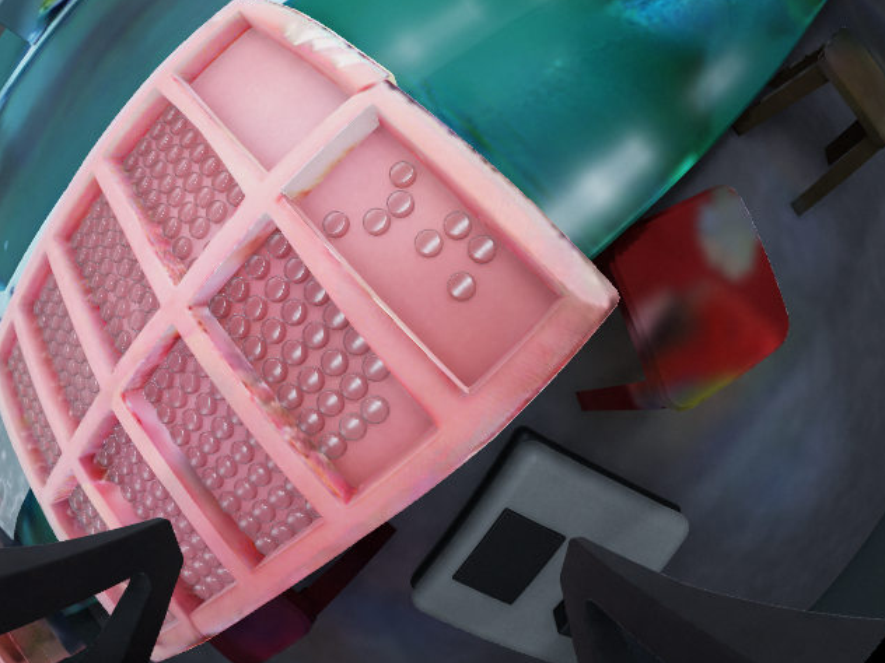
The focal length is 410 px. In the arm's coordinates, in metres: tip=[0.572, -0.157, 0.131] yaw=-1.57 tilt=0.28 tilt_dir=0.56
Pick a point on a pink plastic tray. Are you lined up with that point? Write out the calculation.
Pink plastic tray: pixel (198, 266)
Spot straight below the gripper: (421, 450)
Gap right in the image ≈ -0.121 m
Gap up in the image ≈ 0.085 m
Image right, in the arm's axes = (cos(yaw), sin(yaw)) = (cos(-1.57), sin(-1.57)) = (0.001, -1.000)
Image up, in the arm's axes = (-sin(yaw), cos(yaw)) = (1.000, 0.001)
Move = gap right × image right + gap up × image up = -0.121 × (0.001, -1.000) + 0.085 × (1.000, 0.001) = (0.085, 0.121) m
Goal = tip + move = (0.572, -0.157) + (0.085, 0.121) = (0.657, -0.036) m
Distance to move = √(0.085² + 0.121²) = 0.148 m
Lined up (within 0.02 m)? 0.148 ≥ 0.02, so no
